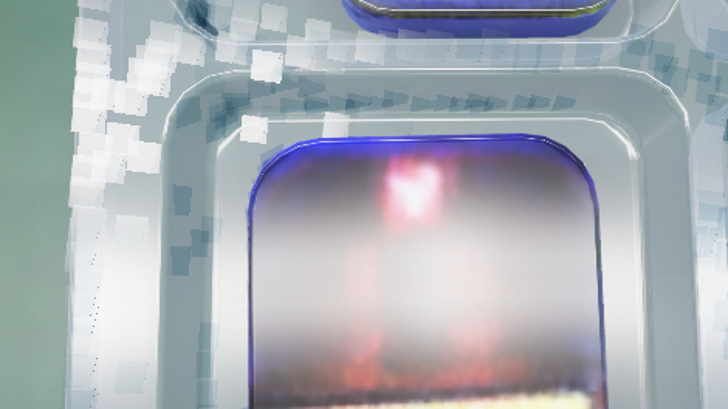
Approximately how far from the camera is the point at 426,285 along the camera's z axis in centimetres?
10.0

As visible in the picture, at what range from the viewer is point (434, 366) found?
99mm

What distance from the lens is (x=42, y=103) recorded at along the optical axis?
13.8cm

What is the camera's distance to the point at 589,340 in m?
0.10

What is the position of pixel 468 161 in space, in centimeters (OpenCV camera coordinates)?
(1.6, -0.6, 10.2)

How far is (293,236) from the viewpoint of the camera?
10.2 centimetres

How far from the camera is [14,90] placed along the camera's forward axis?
0.454ft

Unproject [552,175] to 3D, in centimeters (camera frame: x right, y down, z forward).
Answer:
(2.8, -0.4, 10.1)

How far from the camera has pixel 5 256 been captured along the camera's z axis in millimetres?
135

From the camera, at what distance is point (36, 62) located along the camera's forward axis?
13.9 centimetres

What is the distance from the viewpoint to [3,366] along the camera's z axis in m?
0.13
